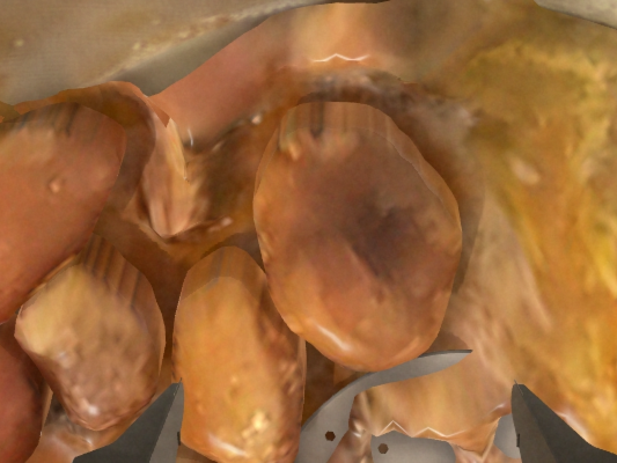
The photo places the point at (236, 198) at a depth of 239 mm.
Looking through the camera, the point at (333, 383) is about 233 mm away.
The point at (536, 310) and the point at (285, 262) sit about 66 mm from each other.
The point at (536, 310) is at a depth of 219 mm.
